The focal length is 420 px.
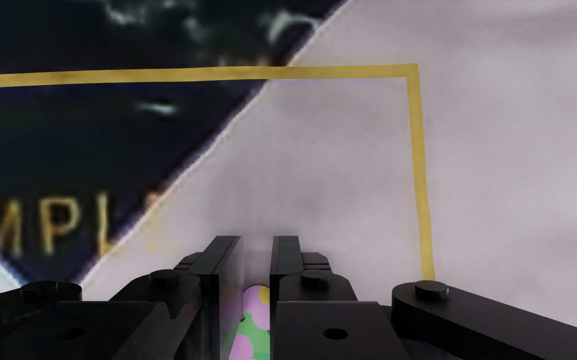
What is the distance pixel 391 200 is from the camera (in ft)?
0.446

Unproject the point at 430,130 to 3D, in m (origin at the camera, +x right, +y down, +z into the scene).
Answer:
(0.047, -0.016, 0.138)

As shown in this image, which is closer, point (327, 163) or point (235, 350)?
point (235, 350)

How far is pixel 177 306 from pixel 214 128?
0.085 meters

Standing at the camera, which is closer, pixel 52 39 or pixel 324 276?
pixel 324 276

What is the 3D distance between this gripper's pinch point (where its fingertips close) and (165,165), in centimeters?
5.3

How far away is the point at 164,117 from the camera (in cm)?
13.7

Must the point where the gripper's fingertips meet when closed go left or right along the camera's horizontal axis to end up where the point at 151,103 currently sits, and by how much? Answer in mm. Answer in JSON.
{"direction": "left", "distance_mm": 37}

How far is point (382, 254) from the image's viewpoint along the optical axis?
13.6 cm

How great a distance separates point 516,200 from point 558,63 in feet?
0.152

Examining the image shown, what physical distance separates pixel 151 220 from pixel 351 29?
9.1 centimetres

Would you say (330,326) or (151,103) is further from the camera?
(151,103)

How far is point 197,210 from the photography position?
0.443ft

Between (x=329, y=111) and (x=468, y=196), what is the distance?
0.054 meters

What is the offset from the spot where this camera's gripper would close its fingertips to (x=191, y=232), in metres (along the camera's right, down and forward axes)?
(-0.023, -0.009, 0.026)

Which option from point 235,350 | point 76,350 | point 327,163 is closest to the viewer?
point 76,350

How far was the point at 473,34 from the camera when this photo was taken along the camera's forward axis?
5.37 inches

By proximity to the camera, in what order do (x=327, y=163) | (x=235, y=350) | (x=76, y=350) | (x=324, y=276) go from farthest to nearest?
1. (x=327, y=163)
2. (x=235, y=350)
3. (x=324, y=276)
4. (x=76, y=350)

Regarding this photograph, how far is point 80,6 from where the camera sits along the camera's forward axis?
138 millimetres

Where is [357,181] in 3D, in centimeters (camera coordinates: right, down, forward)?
(2.2, 0.1, 13.6)

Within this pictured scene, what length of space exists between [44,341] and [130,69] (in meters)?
0.115

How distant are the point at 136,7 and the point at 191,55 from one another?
2.4 centimetres

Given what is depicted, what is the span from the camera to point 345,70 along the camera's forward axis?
137 millimetres

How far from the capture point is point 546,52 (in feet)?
0.442

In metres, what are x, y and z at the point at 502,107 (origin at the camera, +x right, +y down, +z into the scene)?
(0.070, -0.024, 0.137)

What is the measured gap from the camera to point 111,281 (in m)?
0.136

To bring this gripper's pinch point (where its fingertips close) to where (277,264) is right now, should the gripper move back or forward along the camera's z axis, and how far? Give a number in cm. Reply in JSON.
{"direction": "back", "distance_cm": 2.4}
